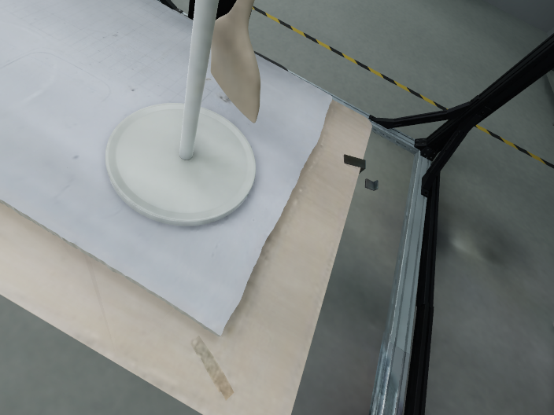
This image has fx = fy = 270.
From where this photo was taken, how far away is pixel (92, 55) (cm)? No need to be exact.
41 centimetres
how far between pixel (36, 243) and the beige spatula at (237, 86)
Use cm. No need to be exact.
29 centimetres
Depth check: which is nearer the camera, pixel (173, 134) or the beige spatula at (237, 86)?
the beige spatula at (237, 86)
